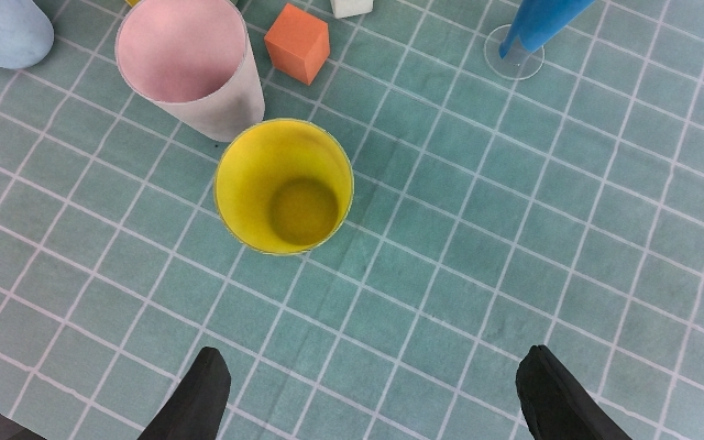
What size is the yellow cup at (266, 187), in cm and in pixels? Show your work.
Actual size ≈ 7.7 cm
Edge pixels: (213, 187), (353, 187)
Size in the image = 353 − 213 = 140 px
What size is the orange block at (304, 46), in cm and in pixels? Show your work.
Actual size ≈ 5.1 cm
Edge pixels: (270, 28), (326, 59)
Size in the image = √((326 − 270)² + (59 − 28)²) = 64 px
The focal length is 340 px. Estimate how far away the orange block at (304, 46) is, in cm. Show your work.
Distance = focal length × actual size / size in the image = 340 × 5.1 / 64 = 27.1 cm
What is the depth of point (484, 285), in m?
0.257
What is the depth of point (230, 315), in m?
0.253
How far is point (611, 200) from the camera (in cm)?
26.9
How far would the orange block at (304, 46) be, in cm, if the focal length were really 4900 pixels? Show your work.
Distance = focal length × actual size / size in the image = 4900 × 5.1 / 64 = 390.5 cm
